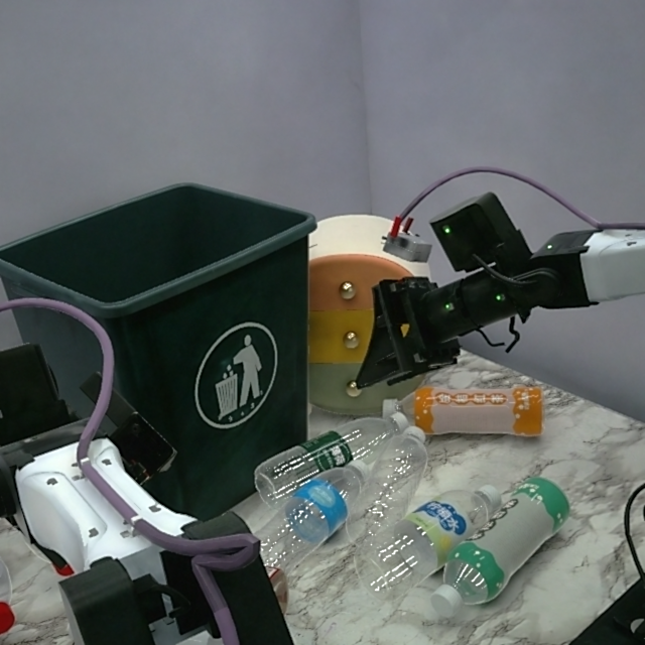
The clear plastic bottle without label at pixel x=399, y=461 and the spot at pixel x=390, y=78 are 26 inches apart.
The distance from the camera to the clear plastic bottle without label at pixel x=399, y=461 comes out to 46 inches.
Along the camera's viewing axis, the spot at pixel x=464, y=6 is 53 inches out.
